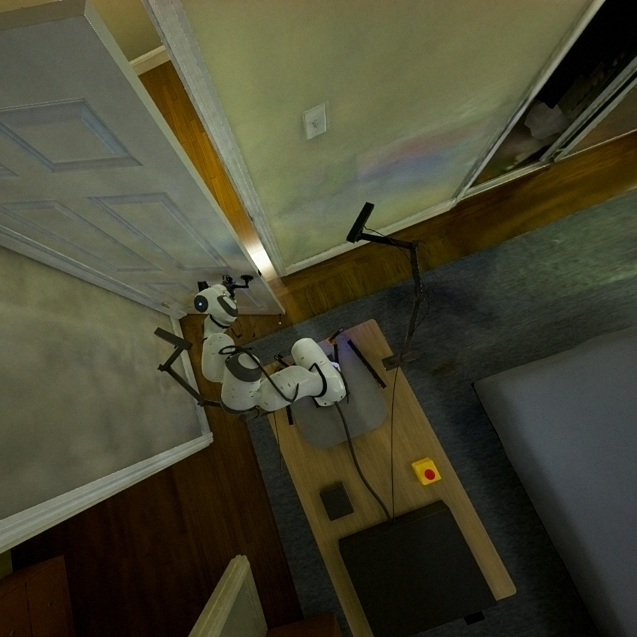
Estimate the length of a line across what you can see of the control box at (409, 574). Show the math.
Physical size ≈ 47.8 cm
Edge pixels: (357, 595), (471, 551)
Apparent size = √((471 - 357)² + (595 - 551)²) = 122 px
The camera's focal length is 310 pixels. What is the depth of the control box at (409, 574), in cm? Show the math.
Distance from the camera = focal length × physical size / apparent size = 310 × 47.8 / 122 = 121.5 cm
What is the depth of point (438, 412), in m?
2.077
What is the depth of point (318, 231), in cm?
197.8
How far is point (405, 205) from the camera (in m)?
2.048
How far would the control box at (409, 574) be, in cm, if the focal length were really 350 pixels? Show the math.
Distance from the camera = focal length × physical size / apparent size = 350 × 47.8 / 122 = 137.1 cm
